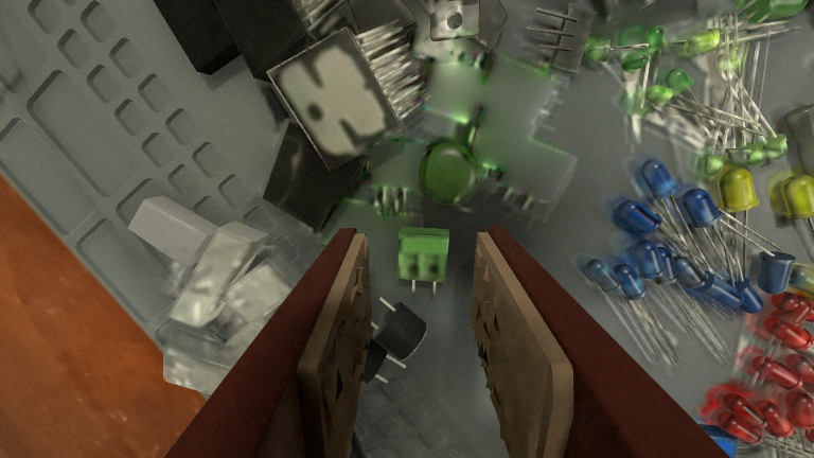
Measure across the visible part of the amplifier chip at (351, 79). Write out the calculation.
Physical span ≈ 2.5 cm
Edges: (327, 37), (387, 142)
Span in pixels = sqrt((387 - 327)^2 + (142 - 37)^2) = 121 px
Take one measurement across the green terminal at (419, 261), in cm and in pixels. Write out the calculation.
Physical span ≈ 1.2 cm
Edges: (398, 260), (446, 263)
Span in pixels = sqrt((446 - 398)^2 + (263 - 260)^2) = 48 px
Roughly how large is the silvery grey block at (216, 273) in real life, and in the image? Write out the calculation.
Physical span ≈ 3.2 cm
Edges: (185, 324), (247, 225)
Span in pixels = sqrt((247 - 185)^2 + (324 - 225)^2) = 117 px
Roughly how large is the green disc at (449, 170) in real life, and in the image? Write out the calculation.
Physical span ≈ 1.4 cm
Edges: (449, 142), (449, 204)
Span in pixels = 204 - 142 = 62 px
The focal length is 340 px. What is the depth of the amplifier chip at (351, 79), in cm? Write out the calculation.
Depth = focal length * physical span / span in pixels = 340 * 2.5 / 121 = 7.0 cm
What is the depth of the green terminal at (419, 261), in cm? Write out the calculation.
Depth = focal length * physical span / span in pixels = 340 * 1.2 / 48 = 8.5 cm
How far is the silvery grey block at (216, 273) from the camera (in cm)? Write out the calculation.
Depth = focal length * physical span / span in pixels = 340 * 3.2 / 117 = 9.3 cm
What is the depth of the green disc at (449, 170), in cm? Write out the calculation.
Depth = focal length * physical span / span in pixels = 340 * 1.4 / 62 = 7.7 cm
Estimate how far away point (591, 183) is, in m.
0.08
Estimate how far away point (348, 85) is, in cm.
7.5
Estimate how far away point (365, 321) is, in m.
0.06
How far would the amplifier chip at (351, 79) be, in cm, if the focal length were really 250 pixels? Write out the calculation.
Depth = focal length * physical span / span in pixels = 250 * 2.5 / 121 = 5.2 cm
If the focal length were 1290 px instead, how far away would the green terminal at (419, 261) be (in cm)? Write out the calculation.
Depth = focal length * physical span / span in pixels = 1290 * 1.2 / 48 = 32.2 cm
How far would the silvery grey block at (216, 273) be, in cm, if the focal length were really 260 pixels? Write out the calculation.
Depth = focal length * physical span / span in pixels = 260 * 3.2 / 117 = 7.1 cm
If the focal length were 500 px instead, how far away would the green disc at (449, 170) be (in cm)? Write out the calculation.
Depth = focal length * physical span / span in pixels = 500 * 1.4 / 62 = 11.3 cm
